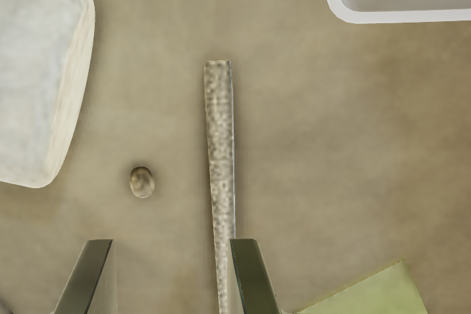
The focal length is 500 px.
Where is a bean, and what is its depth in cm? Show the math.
Location: (144, 178)
Edges: (138, 167), (145, 197)
Apparent size = sqrt((145 - 138)**2 + (197 - 167)**2) = 31 px
True size ~ 1.0 cm
Depth = focal length * true size / apparent size = 500 * 1.0 / 31 = 16.1 cm
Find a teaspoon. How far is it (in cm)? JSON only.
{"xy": [222, 204], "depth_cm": 16.1}
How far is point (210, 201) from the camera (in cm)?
16.8
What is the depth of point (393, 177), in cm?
16.6
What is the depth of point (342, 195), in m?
0.168
